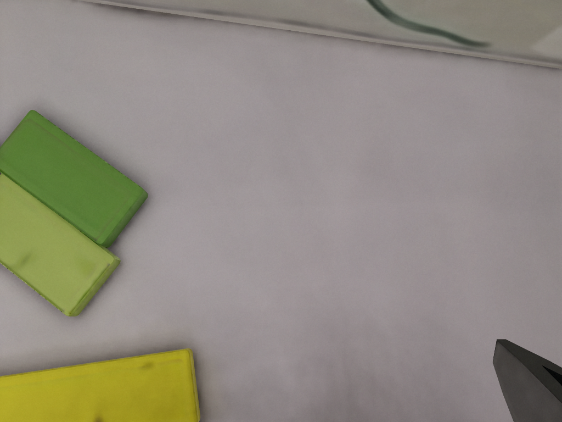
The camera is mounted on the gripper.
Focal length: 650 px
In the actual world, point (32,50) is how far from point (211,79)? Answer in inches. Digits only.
3.2
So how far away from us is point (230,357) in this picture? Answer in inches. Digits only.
10.8
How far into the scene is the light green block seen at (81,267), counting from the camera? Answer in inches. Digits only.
10.5
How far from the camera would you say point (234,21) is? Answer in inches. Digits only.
11.9
